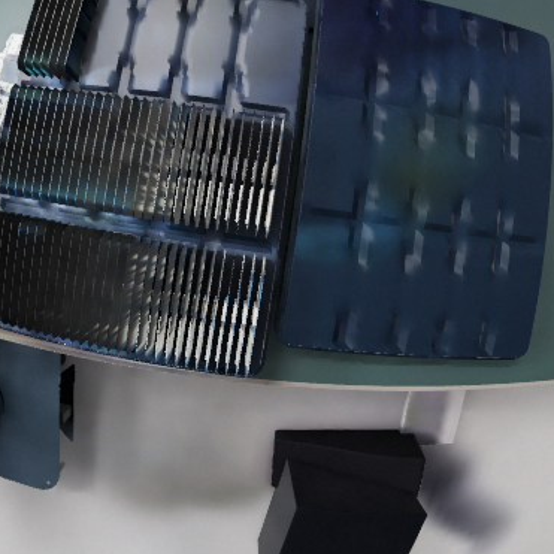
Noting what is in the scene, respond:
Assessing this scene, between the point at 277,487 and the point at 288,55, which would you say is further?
the point at 277,487

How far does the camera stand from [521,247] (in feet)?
1.696

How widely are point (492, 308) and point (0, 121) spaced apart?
0.674 metres

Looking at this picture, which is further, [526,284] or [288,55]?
[526,284]

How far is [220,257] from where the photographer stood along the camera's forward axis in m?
0.474

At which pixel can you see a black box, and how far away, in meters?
(309, 550), 1.122 meters

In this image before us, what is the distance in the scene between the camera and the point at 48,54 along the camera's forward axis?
0.403 metres

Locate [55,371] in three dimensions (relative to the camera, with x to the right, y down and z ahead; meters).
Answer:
(-0.573, 0.271, 1.085)

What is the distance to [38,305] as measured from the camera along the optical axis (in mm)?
428

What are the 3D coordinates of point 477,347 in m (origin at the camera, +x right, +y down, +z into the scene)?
(0.249, 0.095, 0.525)

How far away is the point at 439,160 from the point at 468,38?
0.570 feet

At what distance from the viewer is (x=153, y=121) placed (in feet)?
1.402

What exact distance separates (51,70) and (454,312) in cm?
53.9

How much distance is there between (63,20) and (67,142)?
0.145 m

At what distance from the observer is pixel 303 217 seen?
487 mm

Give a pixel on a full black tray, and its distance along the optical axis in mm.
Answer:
[132, 256], 440 mm

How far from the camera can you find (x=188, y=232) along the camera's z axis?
47.3 cm

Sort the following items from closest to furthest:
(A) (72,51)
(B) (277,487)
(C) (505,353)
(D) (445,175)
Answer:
(A) (72,51) < (D) (445,175) < (C) (505,353) < (B) (277,487)

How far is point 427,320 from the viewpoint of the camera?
51.3cm
